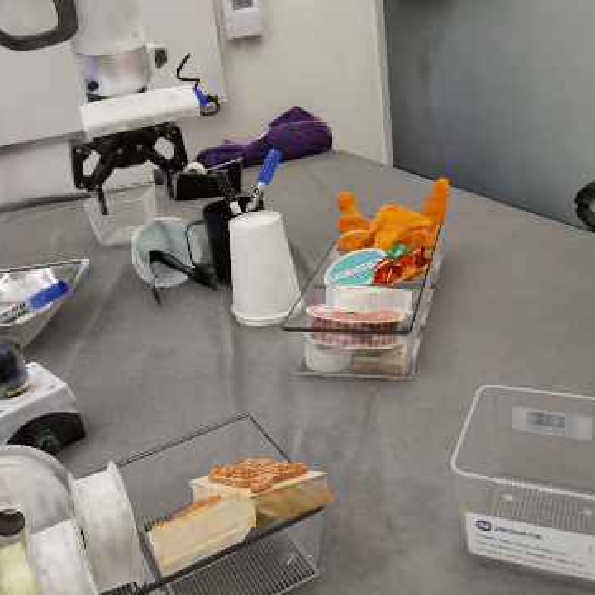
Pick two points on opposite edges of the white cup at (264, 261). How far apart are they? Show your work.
True size ≈ 13.4 cm
Edges: (263, 211), (266, 325)
Apparent size = √((266 − 263)² + (325 − 211)²) = 114 px
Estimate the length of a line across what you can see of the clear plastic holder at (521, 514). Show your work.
True size ≈ 11.8 cm
Edges: (532, 573), (555, 393)
Apparent size = √((555 − 532)² + (573 − 393)²) = 181 px
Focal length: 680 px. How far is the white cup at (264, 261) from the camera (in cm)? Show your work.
Depth = focal length × true size ÷ apparent size = 680 × 13.4 ÷ 114 = 79.9 cm
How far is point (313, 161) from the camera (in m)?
1.504
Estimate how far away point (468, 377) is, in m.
0.630
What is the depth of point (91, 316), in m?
0.882
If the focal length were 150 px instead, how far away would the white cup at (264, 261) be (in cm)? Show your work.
Depth = focal length × true size ÷ apparent size = 150 × 13.4 ÷ 114 = 17.6 cm
